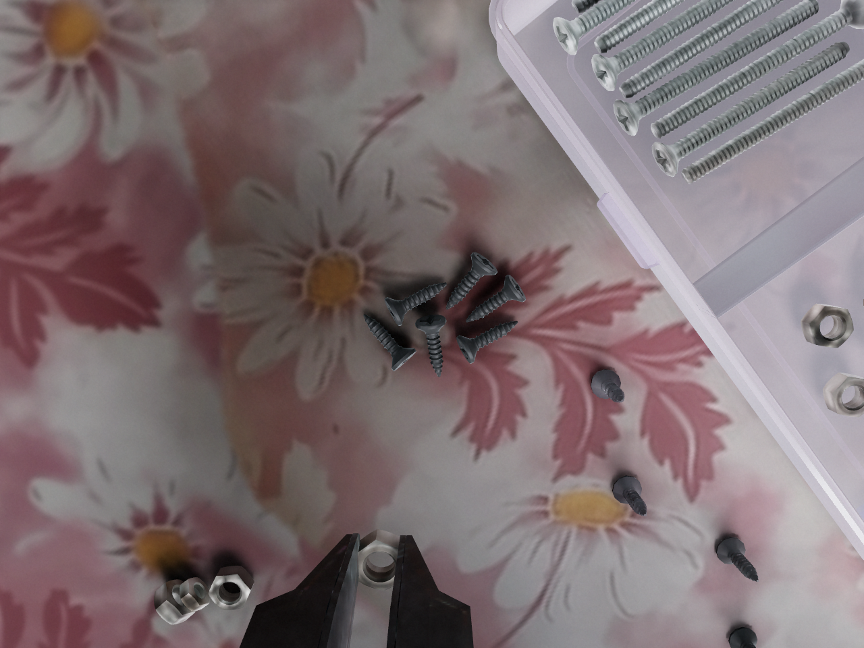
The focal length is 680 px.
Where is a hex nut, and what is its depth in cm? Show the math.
Location: (219, 595)
Opposite edges: (214, 579), (248, 596)
Span in pixels = √((248 - 214)² + (596 - 579)²) = 38 px
Physical span ≈ 1.0 cm
Distance = focal length · physical span / span in pixels = 680 · 1.0 / 38 = 17.9 cm
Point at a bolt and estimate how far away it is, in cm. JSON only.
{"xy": [675, 60], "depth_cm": 16.2}
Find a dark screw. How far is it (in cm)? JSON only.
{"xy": [491, 335], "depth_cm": 17.6}
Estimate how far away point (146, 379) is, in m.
0.182
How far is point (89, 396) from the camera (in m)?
0.182
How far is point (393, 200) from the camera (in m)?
0.174
